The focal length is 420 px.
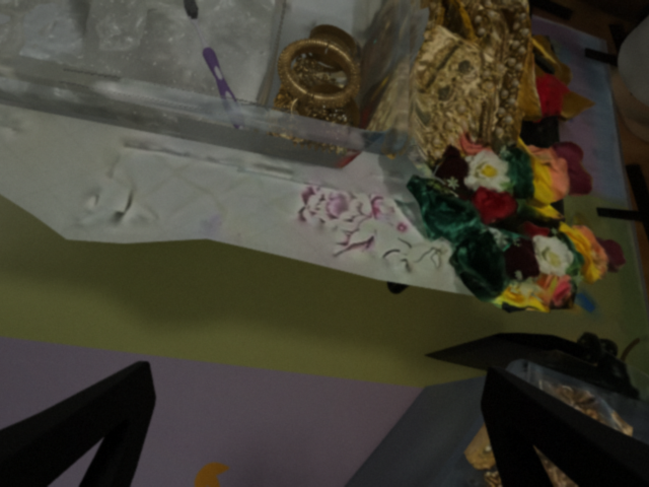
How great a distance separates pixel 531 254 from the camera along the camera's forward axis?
45.0cm

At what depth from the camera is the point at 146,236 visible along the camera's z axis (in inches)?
15.71

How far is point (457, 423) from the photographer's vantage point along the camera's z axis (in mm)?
597

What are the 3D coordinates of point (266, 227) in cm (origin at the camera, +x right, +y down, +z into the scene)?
(-6.1, -1.7, 43.4)

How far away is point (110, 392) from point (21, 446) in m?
0.024

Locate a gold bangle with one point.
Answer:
[288,75]

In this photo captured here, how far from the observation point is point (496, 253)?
44.7cm

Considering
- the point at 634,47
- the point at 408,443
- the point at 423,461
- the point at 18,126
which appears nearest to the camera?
the point at 18,126

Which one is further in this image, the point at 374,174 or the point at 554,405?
the point at 374,174

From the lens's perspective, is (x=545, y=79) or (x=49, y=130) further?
(x=545, y=79)

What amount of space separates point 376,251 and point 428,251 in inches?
2.46

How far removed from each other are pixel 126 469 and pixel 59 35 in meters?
0.481

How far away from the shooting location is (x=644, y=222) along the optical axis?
1.171m

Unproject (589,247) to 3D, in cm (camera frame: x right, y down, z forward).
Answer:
(30.5, 0.4, 49.0)

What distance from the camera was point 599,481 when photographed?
0.069 m

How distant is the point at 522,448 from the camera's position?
9.9cm

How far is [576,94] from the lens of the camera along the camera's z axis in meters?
0.611

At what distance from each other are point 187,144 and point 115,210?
0.104 meters
